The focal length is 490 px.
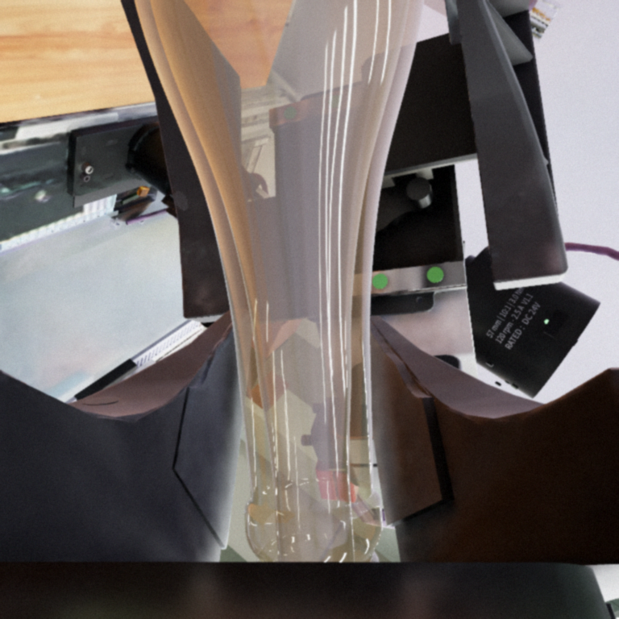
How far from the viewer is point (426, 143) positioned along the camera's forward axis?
6.96 inches

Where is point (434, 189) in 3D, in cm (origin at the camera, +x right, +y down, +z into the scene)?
(4.9, -4.7, 19.3)

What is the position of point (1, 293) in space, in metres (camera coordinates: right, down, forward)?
(-0.332, -0.017, 0.525)

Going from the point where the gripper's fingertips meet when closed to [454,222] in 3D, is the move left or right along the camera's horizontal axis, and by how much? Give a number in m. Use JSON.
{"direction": "right", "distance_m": 0.055}

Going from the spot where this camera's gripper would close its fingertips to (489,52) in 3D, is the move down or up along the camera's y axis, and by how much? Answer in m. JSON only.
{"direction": "up", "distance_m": 0.067}

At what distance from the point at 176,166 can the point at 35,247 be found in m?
0.436

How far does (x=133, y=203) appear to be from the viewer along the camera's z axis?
0.636 metres

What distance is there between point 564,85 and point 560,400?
0.687m

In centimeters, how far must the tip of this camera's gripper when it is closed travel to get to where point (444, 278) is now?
5.9

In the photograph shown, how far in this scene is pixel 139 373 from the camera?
90mm

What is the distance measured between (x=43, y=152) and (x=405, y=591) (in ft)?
1.733

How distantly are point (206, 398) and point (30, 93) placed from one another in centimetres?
43.3

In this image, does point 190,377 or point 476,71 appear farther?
point 476,71

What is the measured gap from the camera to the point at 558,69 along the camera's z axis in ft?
1.946

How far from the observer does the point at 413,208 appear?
0.189 metres

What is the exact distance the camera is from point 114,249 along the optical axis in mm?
647

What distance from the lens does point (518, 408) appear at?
0.229ft

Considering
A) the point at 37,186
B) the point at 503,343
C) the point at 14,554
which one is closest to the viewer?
the point at 14,554

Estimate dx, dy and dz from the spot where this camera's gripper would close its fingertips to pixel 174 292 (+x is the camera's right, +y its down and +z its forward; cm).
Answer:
(-24.0, -3.1, 73.2)

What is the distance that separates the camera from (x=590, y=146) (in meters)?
0.611

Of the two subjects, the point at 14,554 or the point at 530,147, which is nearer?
the point at 14,554

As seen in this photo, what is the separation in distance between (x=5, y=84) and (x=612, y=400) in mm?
481

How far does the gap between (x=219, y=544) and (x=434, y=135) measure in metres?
0.149

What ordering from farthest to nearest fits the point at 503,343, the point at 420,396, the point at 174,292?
the point at 174,292 > the point at 503,343 > the point at 420,396

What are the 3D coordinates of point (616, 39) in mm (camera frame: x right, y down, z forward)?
(349, -307, 555)

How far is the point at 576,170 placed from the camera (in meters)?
0.629

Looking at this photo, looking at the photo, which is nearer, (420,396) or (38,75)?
(420,396)
